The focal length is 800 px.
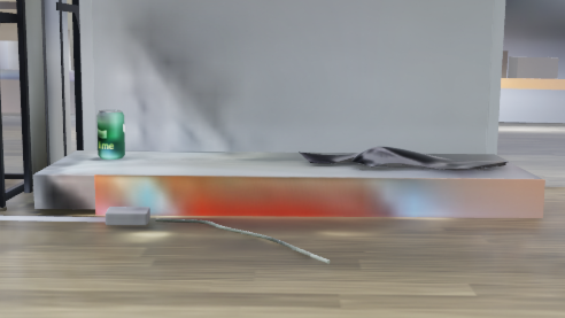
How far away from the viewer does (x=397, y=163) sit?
1.818 m

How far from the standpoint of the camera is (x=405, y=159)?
1835 millimetres

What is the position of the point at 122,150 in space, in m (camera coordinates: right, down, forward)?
(-0.387, -0.019, 1.931)

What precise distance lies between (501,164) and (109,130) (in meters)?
0.934

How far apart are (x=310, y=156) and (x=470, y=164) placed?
37.4cm

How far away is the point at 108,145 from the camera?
1911mm

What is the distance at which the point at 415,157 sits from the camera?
1.851 metres

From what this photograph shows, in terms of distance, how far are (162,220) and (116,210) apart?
0.095 meters

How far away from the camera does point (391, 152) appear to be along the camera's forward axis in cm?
184.0

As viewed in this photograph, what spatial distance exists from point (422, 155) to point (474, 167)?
0.130 meters

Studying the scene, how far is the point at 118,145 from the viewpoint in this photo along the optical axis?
1.920 m

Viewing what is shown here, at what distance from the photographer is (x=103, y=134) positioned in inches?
75.16

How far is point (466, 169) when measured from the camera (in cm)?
180.8

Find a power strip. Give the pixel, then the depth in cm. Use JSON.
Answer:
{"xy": [142, 219], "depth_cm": 161.6}

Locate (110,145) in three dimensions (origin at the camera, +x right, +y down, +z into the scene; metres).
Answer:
(-0.410, -0.033, 1.911)

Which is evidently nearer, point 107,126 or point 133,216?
point 133,216

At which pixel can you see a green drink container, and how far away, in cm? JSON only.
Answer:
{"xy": [114, 125], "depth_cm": 190.7}

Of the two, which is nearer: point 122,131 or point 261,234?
point 261,234

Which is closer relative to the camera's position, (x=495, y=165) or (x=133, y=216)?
(x=133, y=216)
